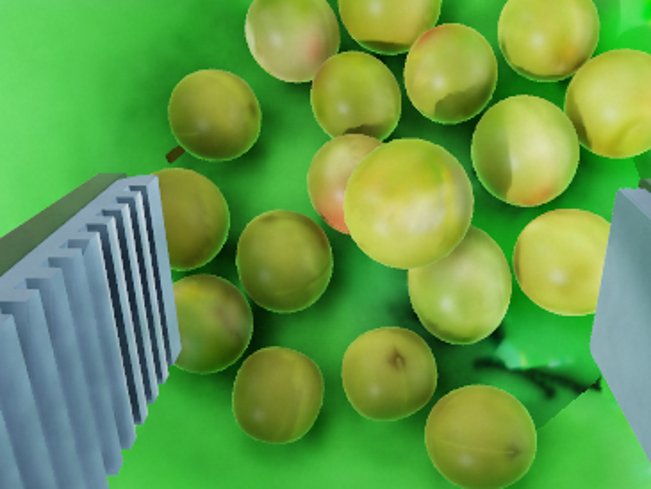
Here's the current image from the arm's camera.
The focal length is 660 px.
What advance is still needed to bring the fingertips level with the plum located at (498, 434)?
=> approx. 7.2 centimetres
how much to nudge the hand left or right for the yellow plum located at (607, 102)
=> right 7.0 centimetres
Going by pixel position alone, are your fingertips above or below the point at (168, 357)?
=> above
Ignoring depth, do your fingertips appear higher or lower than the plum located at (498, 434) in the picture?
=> higher
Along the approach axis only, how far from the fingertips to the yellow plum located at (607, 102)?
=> approx. 13.2 centimetres
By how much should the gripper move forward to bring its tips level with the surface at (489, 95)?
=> approx. 15.1 centimetres
